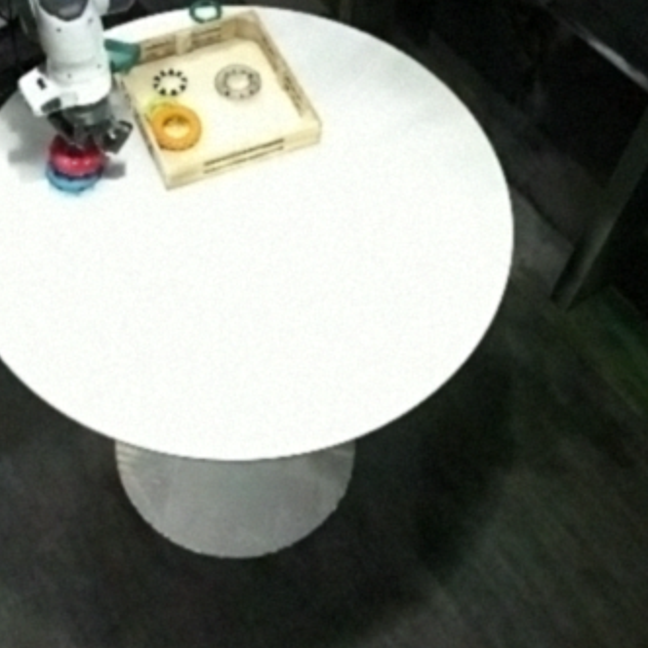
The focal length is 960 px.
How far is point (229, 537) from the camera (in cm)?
231.7
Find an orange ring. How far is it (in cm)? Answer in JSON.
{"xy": [170, 141], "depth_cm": 163.3}
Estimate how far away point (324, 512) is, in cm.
235.1
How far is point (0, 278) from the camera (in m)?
1.51
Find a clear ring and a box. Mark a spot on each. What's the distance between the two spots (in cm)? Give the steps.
Clear ring: at (248, 90), depth ≈ 170.3 cm
Box: at (260, 131), depth ≈ 167.7 cm
Gap in the image plane ≈ 7.7 cm
Depth gap = 170.3 − 167.7 = 2.6 cm
Straight-line distance = √(gap in the image plane² + depth gap²) = √(7.7² + 2.6²) = 8.1 cm
